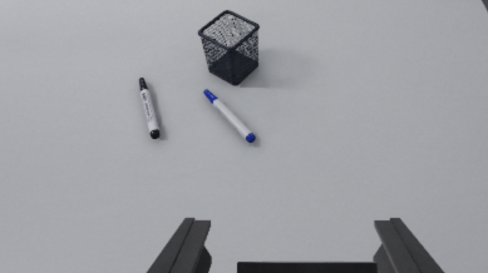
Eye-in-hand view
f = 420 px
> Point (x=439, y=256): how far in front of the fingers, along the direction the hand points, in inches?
Around 12.5 inches to go.
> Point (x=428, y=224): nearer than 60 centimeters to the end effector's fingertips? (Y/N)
Y
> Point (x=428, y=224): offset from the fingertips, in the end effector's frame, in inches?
You'd move 7.7 inches to the right, 6.5 inches down and 13.8 inches forward.
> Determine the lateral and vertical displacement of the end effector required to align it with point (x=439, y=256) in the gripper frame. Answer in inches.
The in-plane displacement from the gripper axis to point (x=439, y=256) amounts to 7.9 inches to the right and 7.6 inches down.
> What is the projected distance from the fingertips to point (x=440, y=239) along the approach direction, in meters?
About 0.334 meters.
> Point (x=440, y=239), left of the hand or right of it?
Right, that's it.
